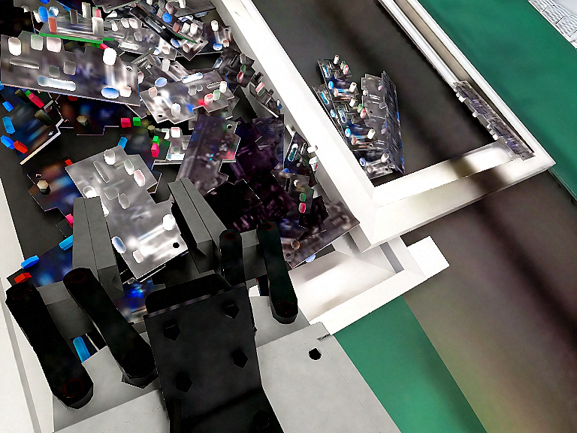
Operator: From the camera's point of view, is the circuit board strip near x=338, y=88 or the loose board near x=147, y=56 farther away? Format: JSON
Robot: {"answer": "circuit board strip"}
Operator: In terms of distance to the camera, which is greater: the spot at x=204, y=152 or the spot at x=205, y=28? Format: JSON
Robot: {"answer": "spot at x=205, y=28"}
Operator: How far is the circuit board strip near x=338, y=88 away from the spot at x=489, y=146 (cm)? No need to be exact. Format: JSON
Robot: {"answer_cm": 24}
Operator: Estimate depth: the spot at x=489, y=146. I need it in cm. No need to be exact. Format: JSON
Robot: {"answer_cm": 52}
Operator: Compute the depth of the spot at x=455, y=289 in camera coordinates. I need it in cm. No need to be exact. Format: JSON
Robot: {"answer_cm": 40}
